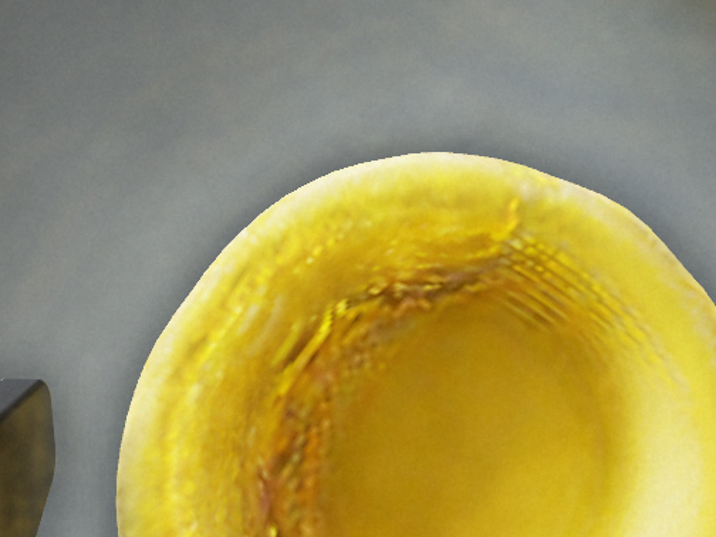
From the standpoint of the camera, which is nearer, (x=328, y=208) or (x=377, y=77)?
(x=328, y=208)

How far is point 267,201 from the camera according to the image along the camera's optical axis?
0.435 ft

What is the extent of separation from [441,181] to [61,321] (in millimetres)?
51

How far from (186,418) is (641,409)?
0.161 feet

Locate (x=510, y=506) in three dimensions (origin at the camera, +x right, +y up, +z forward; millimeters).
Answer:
(18, -28, 126)

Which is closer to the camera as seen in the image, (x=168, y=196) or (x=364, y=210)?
(x=364, y=210)

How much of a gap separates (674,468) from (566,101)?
46 mm

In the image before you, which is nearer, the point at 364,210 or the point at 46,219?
the point at 364,210

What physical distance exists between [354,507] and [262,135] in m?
0.05

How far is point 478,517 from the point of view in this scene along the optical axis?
126mm

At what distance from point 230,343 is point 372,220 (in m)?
0.02

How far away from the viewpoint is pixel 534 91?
133 millimetres

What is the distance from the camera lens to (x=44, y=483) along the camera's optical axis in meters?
0.11

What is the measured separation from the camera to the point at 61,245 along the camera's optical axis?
133 millimetres

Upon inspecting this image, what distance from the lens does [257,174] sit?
0.436 ft

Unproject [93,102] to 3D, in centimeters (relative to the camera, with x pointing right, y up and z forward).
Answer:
(-3.2, 2.0, 13.4)

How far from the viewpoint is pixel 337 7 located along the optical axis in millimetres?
134

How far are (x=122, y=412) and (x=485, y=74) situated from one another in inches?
2.36

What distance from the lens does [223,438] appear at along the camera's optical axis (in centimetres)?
11.8

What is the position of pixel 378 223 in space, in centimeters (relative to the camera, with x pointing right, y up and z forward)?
(0.2, 0.5, 11.4)

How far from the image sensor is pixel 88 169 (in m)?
0.13
